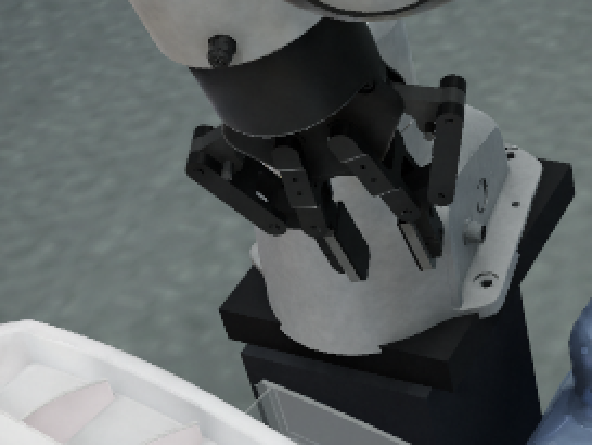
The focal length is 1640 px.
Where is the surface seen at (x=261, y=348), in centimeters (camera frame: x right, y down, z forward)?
(-2.3, 8.4, 109.5)

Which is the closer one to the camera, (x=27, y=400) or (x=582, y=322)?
(x=27, y=400)

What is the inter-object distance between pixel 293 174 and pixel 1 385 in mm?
195

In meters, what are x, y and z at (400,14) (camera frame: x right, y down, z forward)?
(0.033, -0.066, 0.524)

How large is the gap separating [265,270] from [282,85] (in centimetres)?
42.8

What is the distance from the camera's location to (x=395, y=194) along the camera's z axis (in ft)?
2.424

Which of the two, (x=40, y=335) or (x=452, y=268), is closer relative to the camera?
(x=40, y=335)

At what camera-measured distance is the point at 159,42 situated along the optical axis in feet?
2.169

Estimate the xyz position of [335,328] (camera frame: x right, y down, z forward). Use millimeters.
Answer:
(25, 67, 1033)

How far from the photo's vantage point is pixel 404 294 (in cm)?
101.9

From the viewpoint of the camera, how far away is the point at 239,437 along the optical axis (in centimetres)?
73.5

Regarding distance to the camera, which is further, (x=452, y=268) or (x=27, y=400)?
(x=452, y=268)

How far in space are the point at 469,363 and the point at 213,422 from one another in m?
0.326

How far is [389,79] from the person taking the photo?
0.709 meters

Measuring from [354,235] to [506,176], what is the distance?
0.357 m

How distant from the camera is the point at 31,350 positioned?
0.821m

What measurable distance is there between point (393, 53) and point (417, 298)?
6.53 inches

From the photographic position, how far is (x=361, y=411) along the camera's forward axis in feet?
3.510

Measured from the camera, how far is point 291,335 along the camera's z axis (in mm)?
1060

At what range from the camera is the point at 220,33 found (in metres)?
0.636

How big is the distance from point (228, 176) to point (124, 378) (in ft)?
0.378
